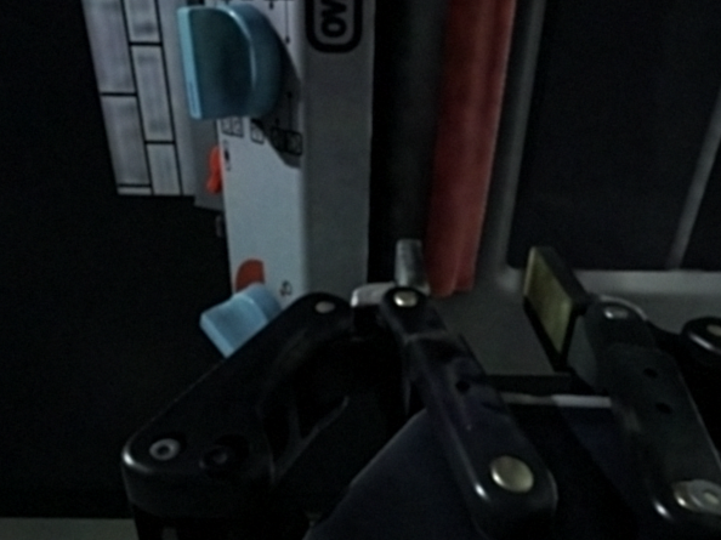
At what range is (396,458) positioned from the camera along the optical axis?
3.32 inches

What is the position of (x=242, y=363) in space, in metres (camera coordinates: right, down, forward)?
(-0.022, 0.017, 0.097)

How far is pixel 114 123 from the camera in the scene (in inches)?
17.99

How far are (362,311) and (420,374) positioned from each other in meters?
0.035

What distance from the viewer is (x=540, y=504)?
0.225ft

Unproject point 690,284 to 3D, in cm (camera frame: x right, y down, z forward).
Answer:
(16.3, 0.7, 26.4)

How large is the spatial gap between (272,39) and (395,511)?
0.165 metres

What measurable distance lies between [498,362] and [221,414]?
0.715 ft

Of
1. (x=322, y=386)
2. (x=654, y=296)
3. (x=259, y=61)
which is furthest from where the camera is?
(x=654, y=296)

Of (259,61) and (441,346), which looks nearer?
(441,346)

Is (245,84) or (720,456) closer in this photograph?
(720,456)

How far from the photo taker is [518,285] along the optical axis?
0.262 m

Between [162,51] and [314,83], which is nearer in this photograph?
[314,83]

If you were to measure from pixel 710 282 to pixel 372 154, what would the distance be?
0.594 feet

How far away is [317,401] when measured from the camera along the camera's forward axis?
121 millimetres

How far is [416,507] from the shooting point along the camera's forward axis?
7.6 cm

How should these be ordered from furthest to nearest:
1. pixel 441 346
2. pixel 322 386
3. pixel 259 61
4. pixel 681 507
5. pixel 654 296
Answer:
pixel 654 296
pixel 259 61
pixel 322 386
pixel 441 346
pixel 681 507

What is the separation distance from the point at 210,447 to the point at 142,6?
437 millimetres

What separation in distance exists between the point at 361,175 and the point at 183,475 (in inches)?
5.83

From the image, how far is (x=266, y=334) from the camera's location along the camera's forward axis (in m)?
0.107

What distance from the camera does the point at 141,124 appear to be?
45.8 centimetres

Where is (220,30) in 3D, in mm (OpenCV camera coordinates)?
(-49, -84, 186)

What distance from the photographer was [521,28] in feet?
0.678
